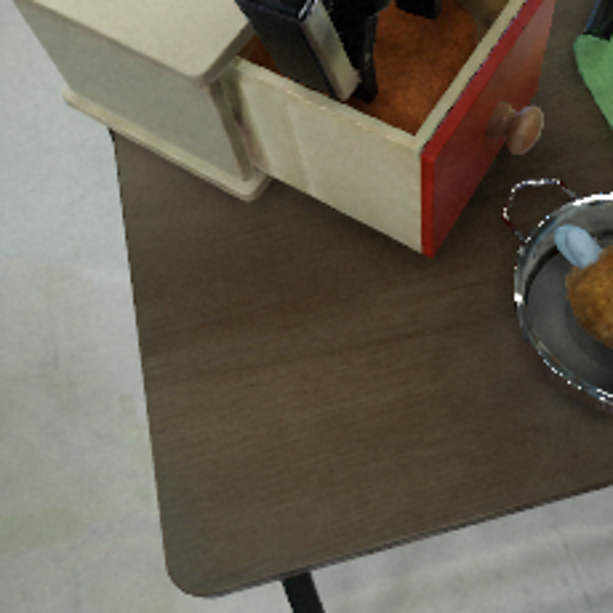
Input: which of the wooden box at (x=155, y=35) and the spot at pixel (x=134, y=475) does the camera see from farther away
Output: the spot at pixel (x=134, y=475)
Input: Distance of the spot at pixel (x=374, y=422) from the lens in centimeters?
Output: ~35.2 centimetres
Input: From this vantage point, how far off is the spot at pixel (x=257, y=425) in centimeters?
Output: ~36.0 centimetres
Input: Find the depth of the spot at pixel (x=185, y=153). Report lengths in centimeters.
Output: ~41.4 centimetres
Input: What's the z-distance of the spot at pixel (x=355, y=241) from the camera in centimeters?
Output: ~38.9 centimetres
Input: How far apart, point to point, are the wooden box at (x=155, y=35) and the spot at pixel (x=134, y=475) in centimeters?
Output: ~85.5 centimetres
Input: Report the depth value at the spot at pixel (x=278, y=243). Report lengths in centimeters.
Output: ~39.5 centimetres
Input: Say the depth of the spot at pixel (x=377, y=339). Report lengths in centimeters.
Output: ~36.7 centimetres
